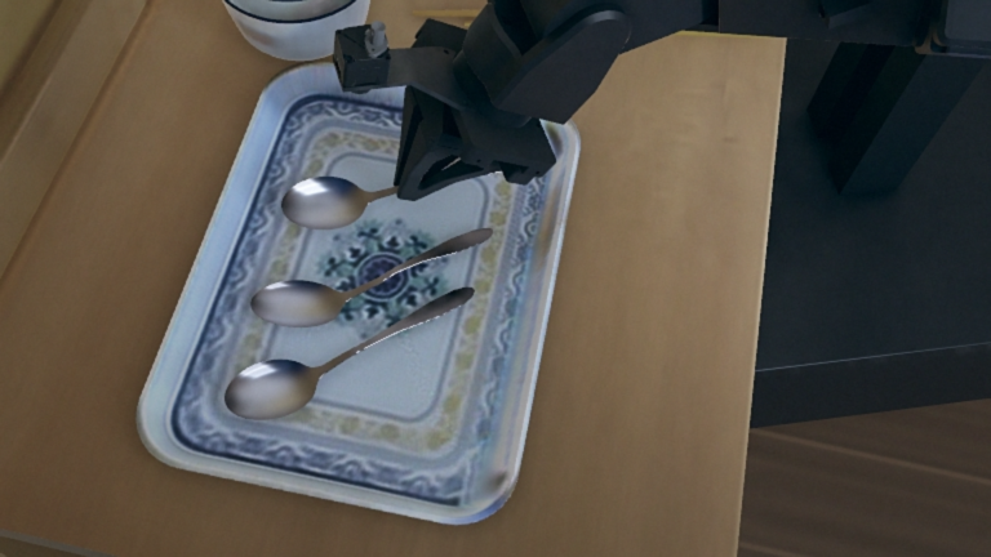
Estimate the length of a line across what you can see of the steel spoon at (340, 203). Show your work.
Real span: about 3.4 cm
Opposite edges: (340, 177), (340, 228)
Span in pixels = 228 - 177 = 51 px
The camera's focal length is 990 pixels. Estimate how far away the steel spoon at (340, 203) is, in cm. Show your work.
Distance from the camera = focal length * real span / span in pixels = 990 * 3.4 / 51 = 66.0 cm
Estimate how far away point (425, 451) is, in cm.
58.8
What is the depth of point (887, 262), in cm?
126.0
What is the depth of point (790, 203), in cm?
129.8
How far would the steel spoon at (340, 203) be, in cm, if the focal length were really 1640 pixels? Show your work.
Distance from the camera = focal length * real span / span in pixels = 1640 * 3.4 / 51 = 109.3 cm
